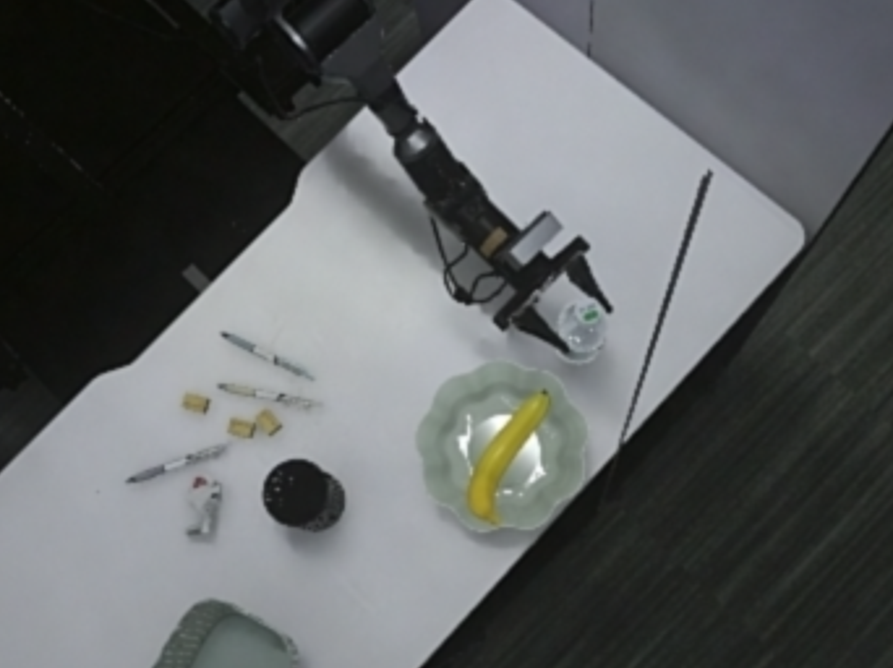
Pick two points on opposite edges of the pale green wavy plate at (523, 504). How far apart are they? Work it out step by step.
True size ≈ 21.8 cm
Edges: (441, 506), (563, 383)
Size in pixels = sqrt((563 - 441)^2 + (506 - 383)^2) = 173 px
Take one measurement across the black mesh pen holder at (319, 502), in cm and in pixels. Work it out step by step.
True size ≈ 8.5 cm
Edges: (288, 526), (318, 467)
Size in pixels = sqrt((318 - 288)^2 + (526 - 467)^2) = 66 px
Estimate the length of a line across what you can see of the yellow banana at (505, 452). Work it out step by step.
True size ≈ 16.4 cm
Edges: (478, 518), (527, 399)
Size in pixels = sqrt((527 - 478)^2 + (518 - 399)^2) = 129 px
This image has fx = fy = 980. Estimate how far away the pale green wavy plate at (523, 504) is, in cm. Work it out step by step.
Distance from the camera = focal length * true size / size in pixels = 980 * 21.8 / 173 = 123.5 cm
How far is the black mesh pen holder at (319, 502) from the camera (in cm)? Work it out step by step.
Distance from the camera = focal length * true size / size in pixels = 980 * 8.5 / 66 = 126.2 cm
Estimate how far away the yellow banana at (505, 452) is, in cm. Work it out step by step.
Distance from the camera = focal length * true size / size in pixels = 980 * 16.4 / 129 = 124.6 cm
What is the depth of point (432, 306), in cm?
133.7
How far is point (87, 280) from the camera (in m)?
1.42
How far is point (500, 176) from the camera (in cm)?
137.0
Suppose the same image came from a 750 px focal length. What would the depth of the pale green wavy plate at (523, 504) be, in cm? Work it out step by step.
Distance from the camera = focal length * true size / size in pixels = 750 * 21.8 / 173 = 94.5 cm
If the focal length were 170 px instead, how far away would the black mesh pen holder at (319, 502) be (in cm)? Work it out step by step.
Distance from the camera = focal length * true size / size in pixels = 170 * 8.5 / 66 = 21.9 cm
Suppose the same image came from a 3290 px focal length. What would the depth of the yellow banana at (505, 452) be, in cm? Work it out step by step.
Distance from the camera = focal length * true size / size in pixels = 3290 * 16.4 / 129 = 418.3 cm
